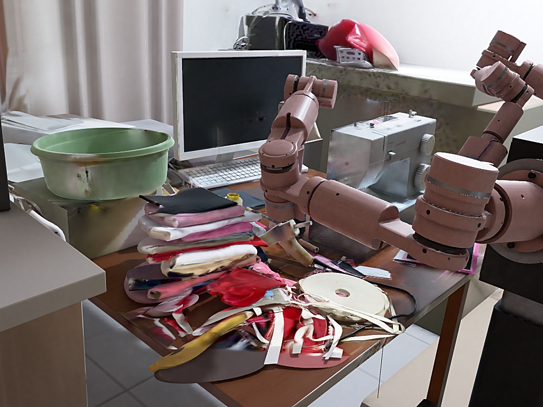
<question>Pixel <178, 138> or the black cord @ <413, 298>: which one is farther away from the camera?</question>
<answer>pixel <178, 138></answer>
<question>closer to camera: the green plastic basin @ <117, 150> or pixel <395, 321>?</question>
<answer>pixel <395, 321></answer>
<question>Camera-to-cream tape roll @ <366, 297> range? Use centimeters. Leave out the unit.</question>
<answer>108.1</answer>
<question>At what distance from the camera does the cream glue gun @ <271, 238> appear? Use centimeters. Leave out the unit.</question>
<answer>122.0</answer>
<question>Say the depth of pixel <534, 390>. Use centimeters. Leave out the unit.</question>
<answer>105.5</answer>
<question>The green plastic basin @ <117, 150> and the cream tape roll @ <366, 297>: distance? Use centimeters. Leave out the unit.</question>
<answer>72.2</answer>
